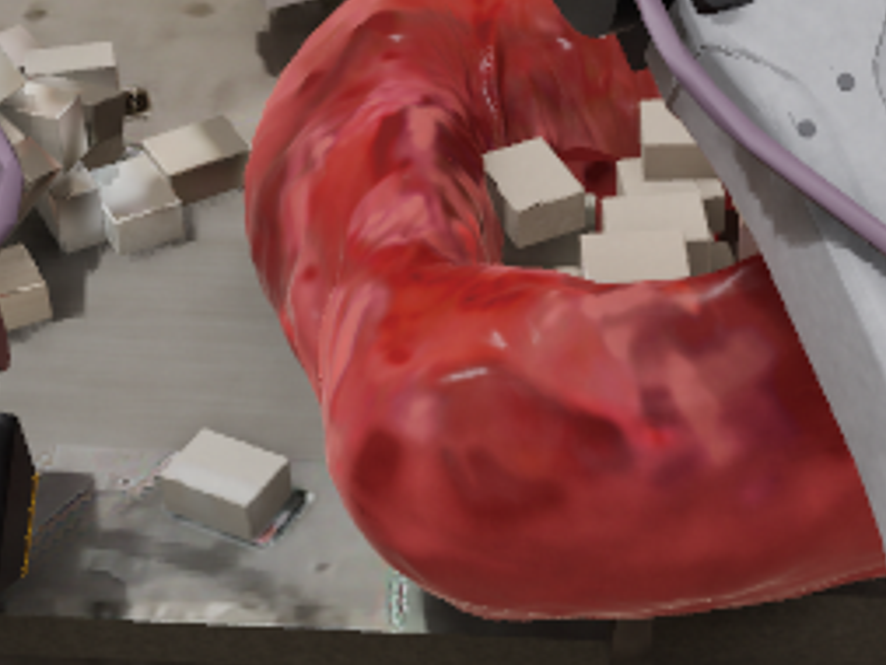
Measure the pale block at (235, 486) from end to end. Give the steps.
Real size ≈ 4.0 cm
Edge pixels: (172, 464), (283, 504)
Size in pixels = √((283 − 172)² + (504 − 464)²) = 118 px
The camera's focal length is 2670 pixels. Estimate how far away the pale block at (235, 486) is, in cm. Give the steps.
Depth = focal length × real size ÷ size in pixels = 2670 × 4.0 ÷ 118 = 90.5 cm
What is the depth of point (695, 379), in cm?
83.6
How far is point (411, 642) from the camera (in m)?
0.90
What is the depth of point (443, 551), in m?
0.83
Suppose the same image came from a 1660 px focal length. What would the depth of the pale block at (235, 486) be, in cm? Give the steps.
Depth = focal length × real size ÷ size in pixels = 1660 × 4.0 ÷ 118 = 56.3 cm
